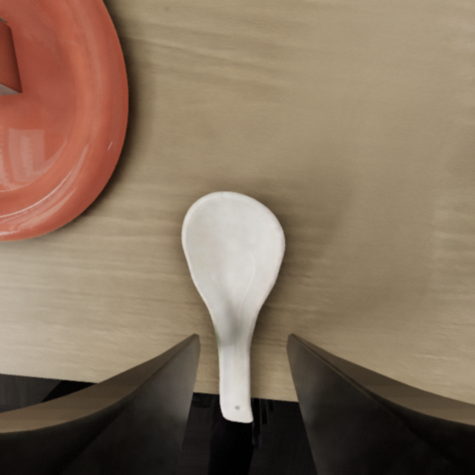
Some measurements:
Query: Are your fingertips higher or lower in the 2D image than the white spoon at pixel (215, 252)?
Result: The fingertips are lower in the 2D image.
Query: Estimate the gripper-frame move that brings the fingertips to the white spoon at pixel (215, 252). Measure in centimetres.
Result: From the current fingertip position, the white spoon is reached by moving 1.4 centimeters to the left, 3.9 centimeters up and 2.0 centimeters forward.
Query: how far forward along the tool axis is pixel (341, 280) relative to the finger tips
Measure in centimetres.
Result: Along the tool axis, pixel (341, 280) sits beyond the tool tip by 1.9 centimeters.
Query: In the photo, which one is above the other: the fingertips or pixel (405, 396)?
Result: In the photo, the fingertips are above pixel (405, 396).
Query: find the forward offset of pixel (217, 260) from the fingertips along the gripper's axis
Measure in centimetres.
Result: Counting only the direction the gripper points, pixel (217, 260) is ahead of the jaw tips by 1.9 centimeters.
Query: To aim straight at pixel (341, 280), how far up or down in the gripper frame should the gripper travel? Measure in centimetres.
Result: In the gripper frame, the vertical correction needed to align with pixel (341, 280) is 2.2 centimeters up.
